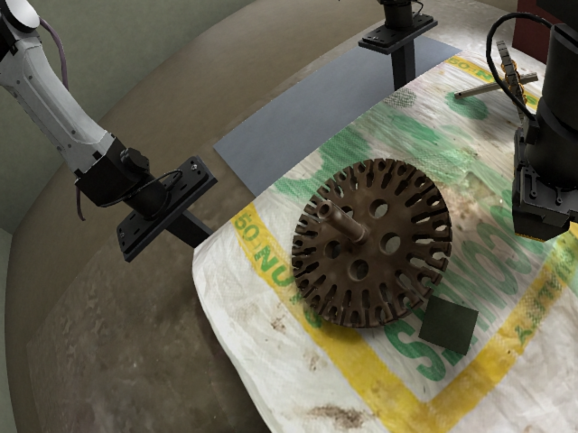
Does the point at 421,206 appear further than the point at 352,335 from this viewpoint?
No

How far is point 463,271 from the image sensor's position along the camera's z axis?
244mm

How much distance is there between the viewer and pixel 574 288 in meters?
0.179

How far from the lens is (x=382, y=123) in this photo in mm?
373

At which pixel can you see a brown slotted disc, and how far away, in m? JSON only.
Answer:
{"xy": [357, 249], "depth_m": 0.253}

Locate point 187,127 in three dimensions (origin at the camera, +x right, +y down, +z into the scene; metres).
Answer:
(-0.472, -0.413, 1.167)

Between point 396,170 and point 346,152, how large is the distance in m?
0.125

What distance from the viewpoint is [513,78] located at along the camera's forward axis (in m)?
0.229

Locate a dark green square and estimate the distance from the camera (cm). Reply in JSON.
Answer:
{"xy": [447, 330], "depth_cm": 22.2}

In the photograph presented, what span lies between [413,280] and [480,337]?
11.2 cm

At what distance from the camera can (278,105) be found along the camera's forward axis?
991 mm

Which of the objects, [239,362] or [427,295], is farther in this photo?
[239,362]

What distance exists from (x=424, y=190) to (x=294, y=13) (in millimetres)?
1832

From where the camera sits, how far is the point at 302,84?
101.2 centimetres

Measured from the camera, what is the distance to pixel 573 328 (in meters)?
0.161

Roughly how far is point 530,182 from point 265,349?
296mm

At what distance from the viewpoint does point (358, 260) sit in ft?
0.820

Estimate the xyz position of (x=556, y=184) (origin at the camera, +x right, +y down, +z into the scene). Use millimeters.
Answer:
(195, -23, 130)

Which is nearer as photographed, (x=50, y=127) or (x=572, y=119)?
(x=572, y=119)
